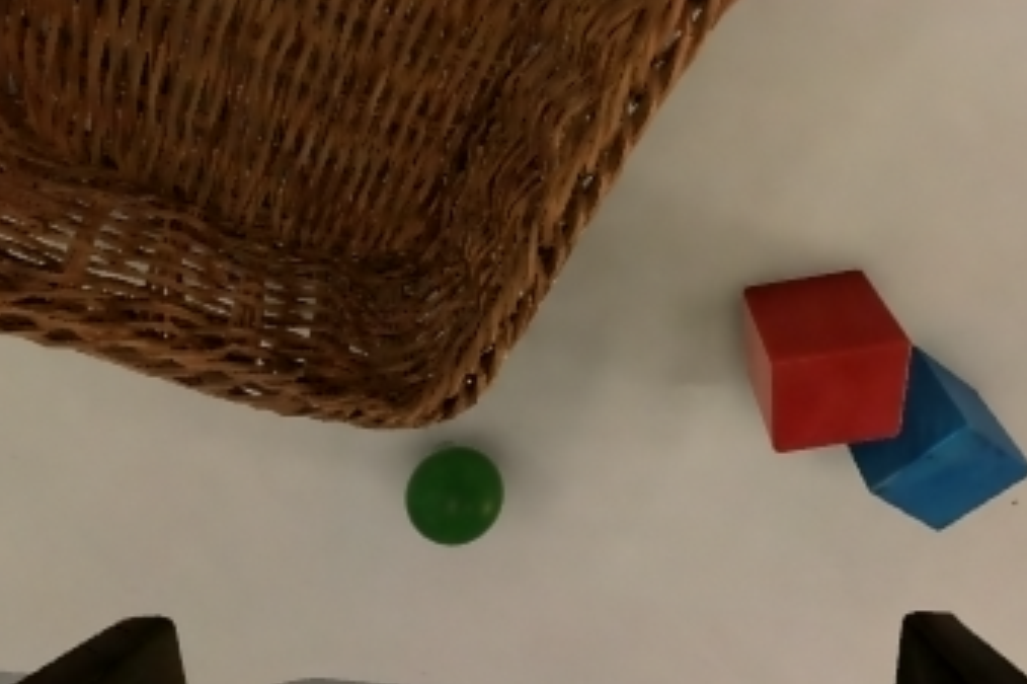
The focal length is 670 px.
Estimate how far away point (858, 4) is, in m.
0.21
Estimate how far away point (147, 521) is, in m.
0.34
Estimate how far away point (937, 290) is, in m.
0.28
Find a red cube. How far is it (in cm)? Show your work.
Position in the image: (837, 329)
Edges: (817, 277), (841, 443)
Size in the image = √((841 − 817)² + (443 − 277)²) = 168 px
True size ≈ 6.5 cm
Depth = focal length × true size ÷ size in the image = 670 × 6.5 ÷ 168 = 25.9 cm
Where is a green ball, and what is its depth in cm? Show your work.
Position in the image: (460, 475)
Edges: (421, 462), (488, 530)
Size in the image = √((488 − 421)² + (530 − 462)²) = 95 px
True size ≈ 4.2 cm
Depth = focal length × true size ÷ size in the image = 670 × 4.2 ÷ 95 = 29.6 cm
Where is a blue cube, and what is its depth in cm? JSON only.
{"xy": [970, 445], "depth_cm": 26.6}
